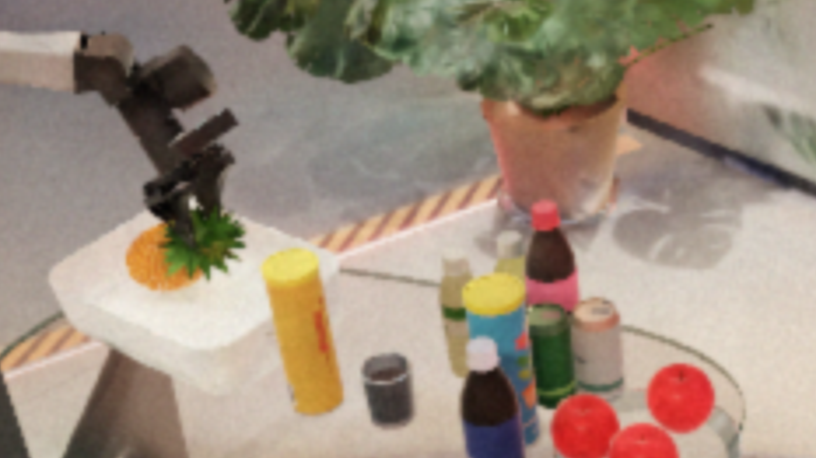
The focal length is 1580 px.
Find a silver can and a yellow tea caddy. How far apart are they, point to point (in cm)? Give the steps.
Silver can: pixel (600, 358), depth ≈ 179.6 cm
Yellow tea caddy: pixel (306, 344), depth ≈ 183.6 cm
Gap across the image ≈ 33.9 cm
Depth gap = 183.6 − 179.6 = 4.0 cm
Total distance = √(gap across the image² + depth gap²) = √(33.9² + 4.0²) = 34.1 cm
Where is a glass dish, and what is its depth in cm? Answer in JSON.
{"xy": [705, 456], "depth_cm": 173.1}
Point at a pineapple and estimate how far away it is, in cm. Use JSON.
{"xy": [176, 267], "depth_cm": 207.5}
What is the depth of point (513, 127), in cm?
282.0
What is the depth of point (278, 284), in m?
1.792
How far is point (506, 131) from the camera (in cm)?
284.4
